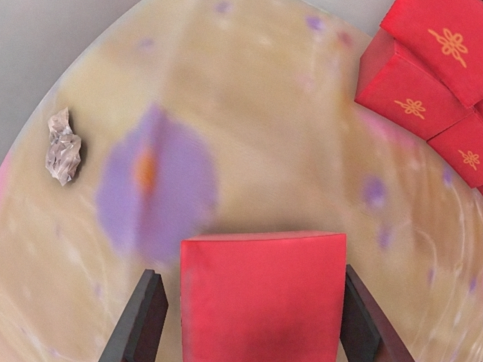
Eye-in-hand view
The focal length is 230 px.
How far is the spot at column 368, row 148 from the tool's pointing line, up or down, in the wrist camera image?
A: 49 mm down B: 49 mm up

B

The crumpled wrapper vs the spot at column 218, row 48, closer to tool tip?
A: the crumpled wrapper B: the spot at column 218, row 48

A

The spot at column 123, row 170 is the target. How far do I shift sideways and vertically to align?
A: 76 mm right; 36 mm up B: 76 mm left; 36 mm up C: 76 mm right; 36 mm down D: 76 mm left; 36 mm down

B

How much reach is still needed along the approach axis to get level with the spot at column 368, row 148?
A: 17 mm B: 34 mm C: 67 mm D: 134 mm

C

